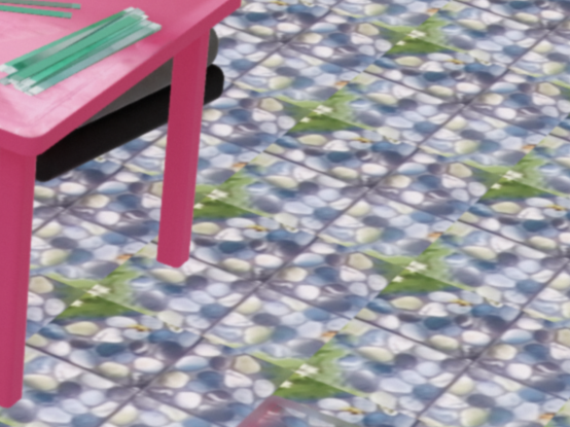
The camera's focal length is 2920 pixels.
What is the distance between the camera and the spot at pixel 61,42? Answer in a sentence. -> The distance between the lens and the spot at pixel 61,42 is 4.46 metres.
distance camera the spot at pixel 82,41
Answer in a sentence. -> The distance from the camera to the spot at pixel 82,41 comes out to 4.44 metres.
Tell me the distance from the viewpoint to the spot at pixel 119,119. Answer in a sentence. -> The image puts the spot at pixel 119,119 at a depth of 5.10 metres.
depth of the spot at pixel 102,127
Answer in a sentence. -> The camera is separated from the spot at pixel 102,127 by 5.07 metres.
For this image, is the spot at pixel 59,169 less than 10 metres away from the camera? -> Yes.
